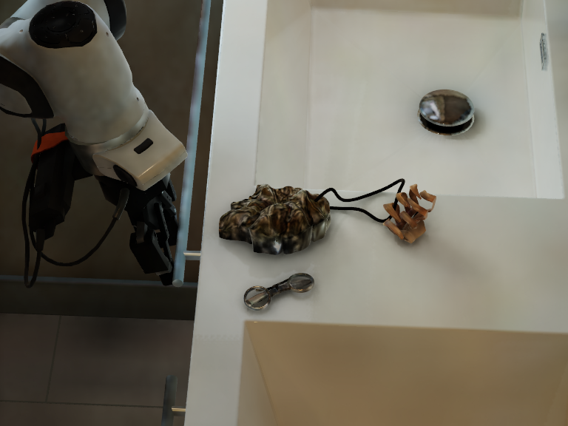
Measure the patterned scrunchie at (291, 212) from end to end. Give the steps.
Actual span ≈ 10.7 cm
Edge pixels: (225, 213), (329, 226)
Span in pixels = √((329 − 225)² + (226 − 213)²) = 105 px
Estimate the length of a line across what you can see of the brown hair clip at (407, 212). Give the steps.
Actual span ≈ 5.2 cm
Edge pixels: (394, 234), (419, 193)
Span in pixels = √((419 − 394)² + (234 − 193)²) = 48 px
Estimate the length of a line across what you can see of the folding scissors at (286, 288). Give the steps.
Actual span ≈ 7.6 cm
Edge pixels: (244, 302), (314, 280)
Span in pixels = √((314 − 244)² + (302 − 280)²) = 73 px
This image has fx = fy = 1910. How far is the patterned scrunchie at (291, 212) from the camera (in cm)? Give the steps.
Distance from the camera = focal length × actual span / span in pixels = 1910 × 10.7 / 105 = 194.6 cm
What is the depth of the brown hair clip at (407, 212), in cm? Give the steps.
Distance from the camera = focal length × actual span / span in pixels = 1910 × 5.2 / 48 = 206.9 cm
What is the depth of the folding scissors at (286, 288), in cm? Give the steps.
Distance from the camera = focal length × actual span / span in pixels = 1910 × 7.6 / 73 = 198.8 cm
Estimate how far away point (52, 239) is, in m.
3.006
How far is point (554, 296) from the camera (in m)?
1.914
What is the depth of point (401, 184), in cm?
197.6
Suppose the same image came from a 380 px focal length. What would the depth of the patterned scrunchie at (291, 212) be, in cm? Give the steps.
Distance from the camera = focal length × actual span / span in pixels = 380 × 10.7 / 105 = 38.7 cm
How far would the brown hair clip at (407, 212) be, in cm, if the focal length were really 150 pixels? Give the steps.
Distance from the camera = focal length × actual span / span in pixels = 150 × 5.2 / 48 = 16.2 cm
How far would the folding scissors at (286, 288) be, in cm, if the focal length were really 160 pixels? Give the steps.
Distance from the camera = focal length × actual span / span in pixels = 160 × 7.6 / 73 = 16.7 cm
